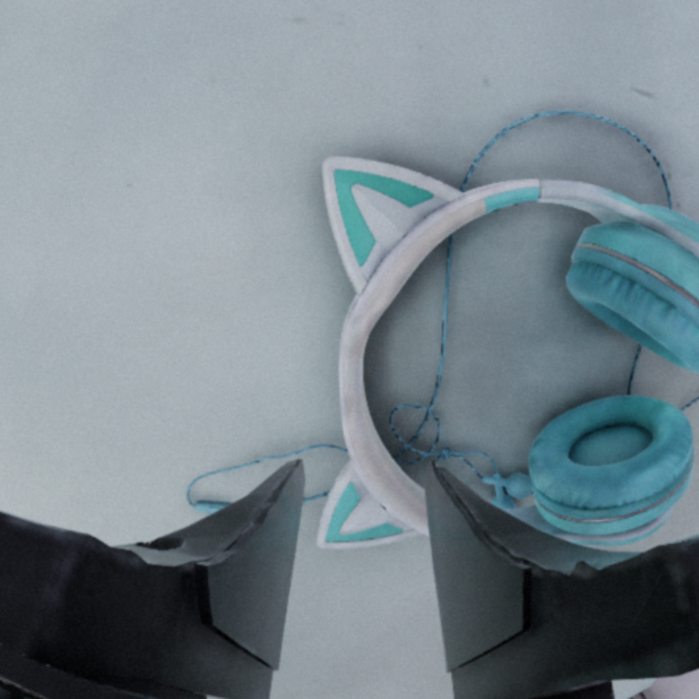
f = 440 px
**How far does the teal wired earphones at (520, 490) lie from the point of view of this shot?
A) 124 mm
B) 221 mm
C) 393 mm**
B

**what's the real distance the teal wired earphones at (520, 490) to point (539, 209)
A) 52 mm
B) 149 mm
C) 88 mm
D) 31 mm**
B

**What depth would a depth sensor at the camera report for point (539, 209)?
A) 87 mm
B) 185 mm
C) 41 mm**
B

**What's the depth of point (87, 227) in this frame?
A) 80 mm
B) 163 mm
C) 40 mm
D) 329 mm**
B

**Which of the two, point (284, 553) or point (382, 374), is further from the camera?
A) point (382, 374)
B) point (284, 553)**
A

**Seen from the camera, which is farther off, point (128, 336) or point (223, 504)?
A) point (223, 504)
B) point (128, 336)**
A

